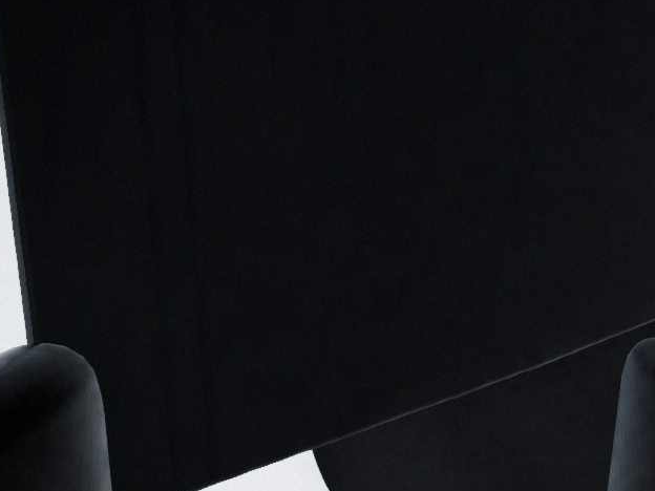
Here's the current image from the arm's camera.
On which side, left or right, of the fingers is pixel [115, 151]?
left
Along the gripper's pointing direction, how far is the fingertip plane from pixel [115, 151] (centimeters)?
4.1 centimeters
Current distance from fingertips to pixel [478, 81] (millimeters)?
82 millimeters
